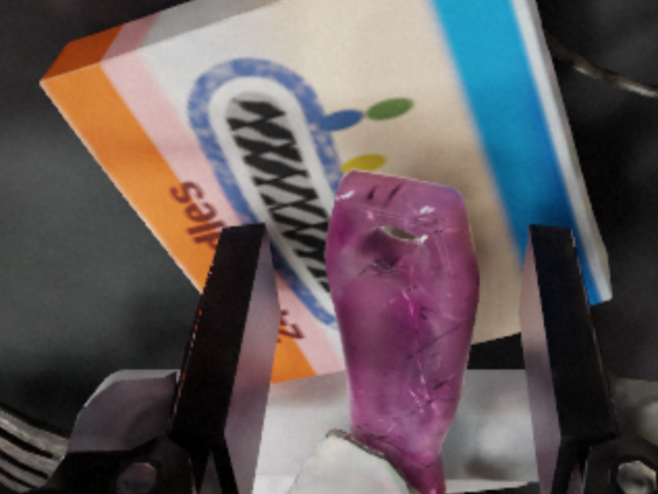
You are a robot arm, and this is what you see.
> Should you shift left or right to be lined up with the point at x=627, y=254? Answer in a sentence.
With the gripper as reference, the point at x=627, y=254 sits to the right.
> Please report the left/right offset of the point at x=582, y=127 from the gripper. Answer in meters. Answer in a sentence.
Relative to the jaws, the side-to-side position of the point at x=582, y=127 is 0.029 m right.
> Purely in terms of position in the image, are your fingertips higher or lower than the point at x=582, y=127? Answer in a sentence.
In the image, the fingertips appear lower than the point at x=582, y=127.
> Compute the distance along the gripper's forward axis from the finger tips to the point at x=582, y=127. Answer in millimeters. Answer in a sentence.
The remaining forward travel before the fingers are even with the point at x=582, y=127 is 15 mm.
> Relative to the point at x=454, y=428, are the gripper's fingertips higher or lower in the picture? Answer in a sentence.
The gripper's fingertips are higher in the picture.
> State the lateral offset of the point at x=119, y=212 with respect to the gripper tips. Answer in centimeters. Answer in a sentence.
The off-center distance of the point at x=119, y=212 from the gripper centerline is 4.9 cm left.
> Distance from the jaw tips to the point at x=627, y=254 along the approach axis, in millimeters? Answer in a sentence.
Counting only the direction the gripper points, the point at x=627, y=254 is ahead of the jaw tips by 15 mm.
